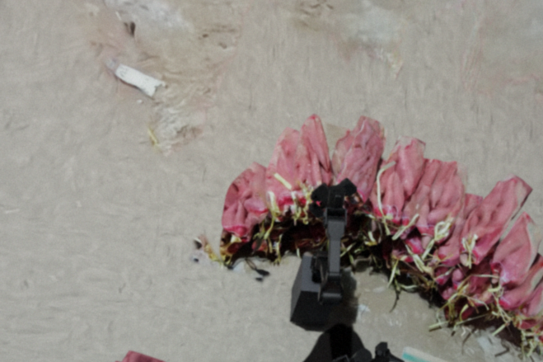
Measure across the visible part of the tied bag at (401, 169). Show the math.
Physical size ~ 34.9 cm
Edges: (379, 217), (416, 138)
Apparent size = sqrt((416 - 379)**2 + (217 - 138)**2) = 87 px
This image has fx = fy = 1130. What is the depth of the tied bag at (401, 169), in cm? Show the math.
Distance = focal length * physical size / apparent size = 1130 * 34.9 / 87 = 453.3 cm
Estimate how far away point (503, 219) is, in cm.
421.8
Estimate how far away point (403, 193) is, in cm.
422.9
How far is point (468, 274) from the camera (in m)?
4.306
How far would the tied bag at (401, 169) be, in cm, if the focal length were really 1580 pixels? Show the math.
Distance = focal length * physical size / apparent size = 1580 * 34.9 / 87 = 633.8 cm
